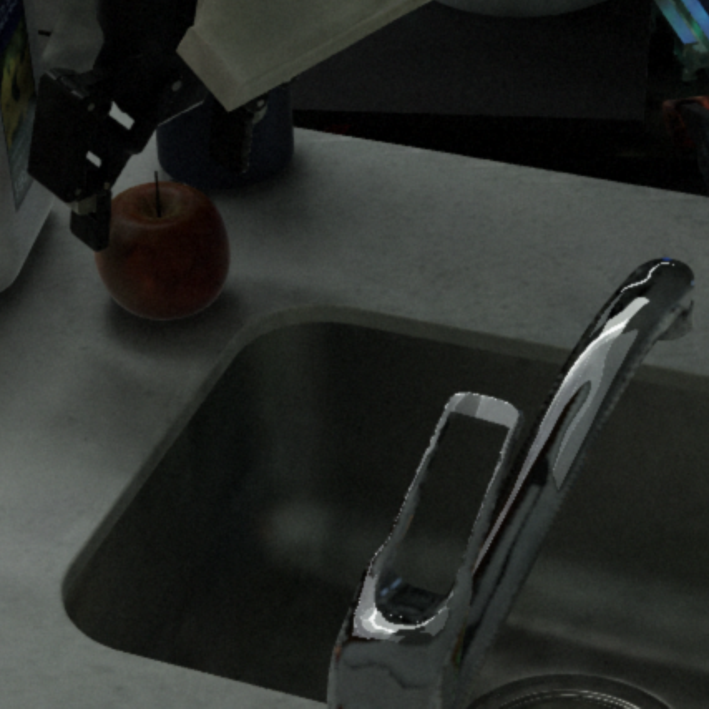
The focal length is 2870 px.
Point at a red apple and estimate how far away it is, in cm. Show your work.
Location: (186, 273)
Edges: (141, 316), (188, 186)
Size in pixels = √((188 − 141)² + (316 − 186)²) = 138 px
True size ≈ 6.7 cm
Depth = focal length × true size ÷ size in pixels = 2870 × 6.7 ÷ 138 = 139.3 cm
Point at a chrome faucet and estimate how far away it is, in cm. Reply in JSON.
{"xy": [397, 641], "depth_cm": 102.7}
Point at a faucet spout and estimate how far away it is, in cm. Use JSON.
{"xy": [548, 454], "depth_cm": 108.9}
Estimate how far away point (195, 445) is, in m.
1.374
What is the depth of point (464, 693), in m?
1.068
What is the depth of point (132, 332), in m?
1.385
